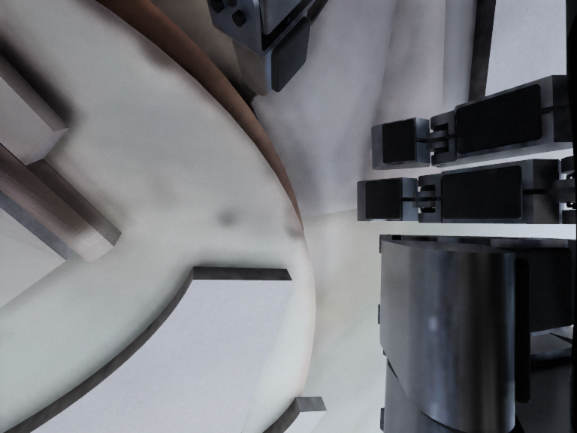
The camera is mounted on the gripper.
Q1. Let me know the depth of the surface at (x=360, y=195). Reply in plain English.
A1. About 15.4 cm from the camera.

Q2. For this photo, is the surface at (x=546, y=357) or the long strip seen at (x=70, y=217) closer to the camera? Reply in plain English.
A2. I'd say the surface at (x=546, y=357).

Q3. Which sits closer to the camera, the surface at (x=351, y=117) or the surface at (x=128, y=2), in this frame? Reply in plain English.
A3. Closer: the surface at (x=128, y=2)

Q4. What's the depth of the surface at (x=83, y=62) in this frame? Reply in plain English.
A4. It's about 8.3 cm away.

Q5. Estimate the camera's range to the surface at (x=372, y=407). Reply in plain English.
A5. 31.1 cm from the camera.

Q6. Estimate the distance between the camera and the surface at (x=469, y=96). Reply in plain English.
A6. Looks like 18.1 cm.

